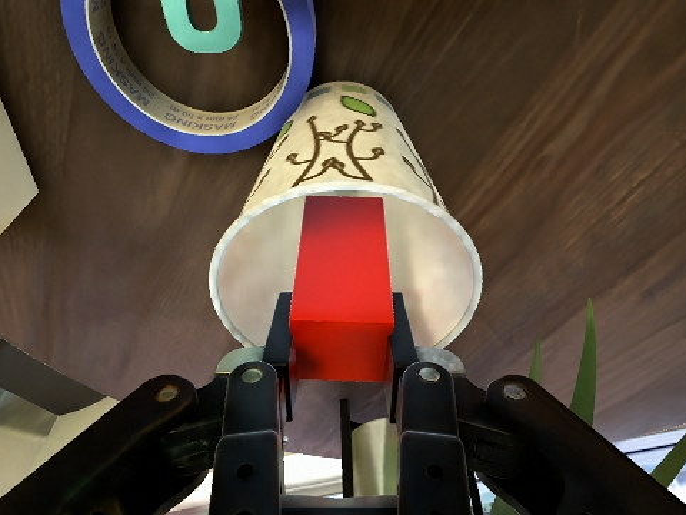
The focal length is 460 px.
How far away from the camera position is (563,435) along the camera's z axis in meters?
0.092

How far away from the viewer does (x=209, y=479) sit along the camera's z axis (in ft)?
3.080

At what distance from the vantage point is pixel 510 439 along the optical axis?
3.98 inches

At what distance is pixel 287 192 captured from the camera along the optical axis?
0.122 meters

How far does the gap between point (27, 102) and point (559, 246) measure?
0.301 meters

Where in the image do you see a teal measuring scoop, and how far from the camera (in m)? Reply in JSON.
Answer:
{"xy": [226, 29], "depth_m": 0.134}

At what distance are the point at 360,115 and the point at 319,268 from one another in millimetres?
69

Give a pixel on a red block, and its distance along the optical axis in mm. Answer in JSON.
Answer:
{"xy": [345, 263], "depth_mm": 140}

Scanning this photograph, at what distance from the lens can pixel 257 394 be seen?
0.336 ft

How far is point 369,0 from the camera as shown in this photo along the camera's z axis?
193 millimetres

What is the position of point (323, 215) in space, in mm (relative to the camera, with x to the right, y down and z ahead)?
(-7, -15, 158)

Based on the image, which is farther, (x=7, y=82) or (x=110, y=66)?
(x=7, y=82)

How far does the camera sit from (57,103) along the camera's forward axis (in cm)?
22.1

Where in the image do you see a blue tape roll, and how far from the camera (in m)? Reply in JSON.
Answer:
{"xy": [193, 125], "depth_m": 0.211}

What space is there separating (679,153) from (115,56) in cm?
28.1

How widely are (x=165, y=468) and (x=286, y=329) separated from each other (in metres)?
0.045

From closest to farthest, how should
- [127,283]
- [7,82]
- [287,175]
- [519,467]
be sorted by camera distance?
1. [519,467]
2. [287,175]
3. [7,82]
4. [127,283]

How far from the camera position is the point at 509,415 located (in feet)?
0.322

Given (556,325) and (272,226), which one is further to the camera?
(556,325)

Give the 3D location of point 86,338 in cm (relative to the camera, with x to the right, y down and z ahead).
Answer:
(-19.0, 6.0, 33.7)
